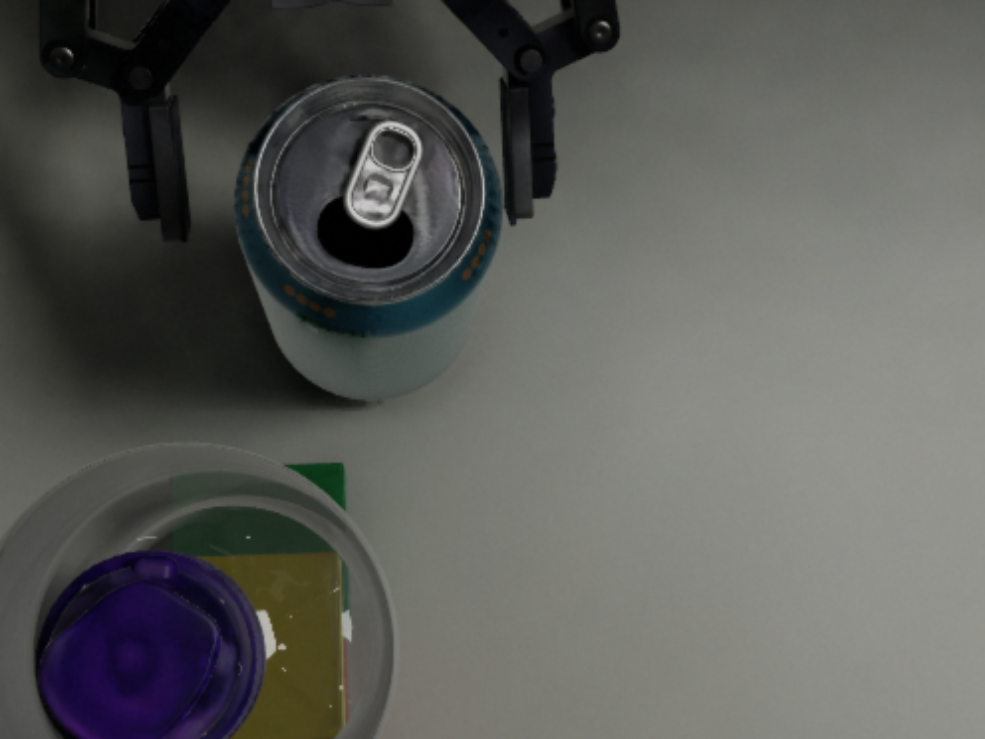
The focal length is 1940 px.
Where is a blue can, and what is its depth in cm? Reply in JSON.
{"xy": [354, 171], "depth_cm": 45.4}
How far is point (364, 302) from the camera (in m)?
0.45
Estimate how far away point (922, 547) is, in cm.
63.8
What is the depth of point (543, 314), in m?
0.63
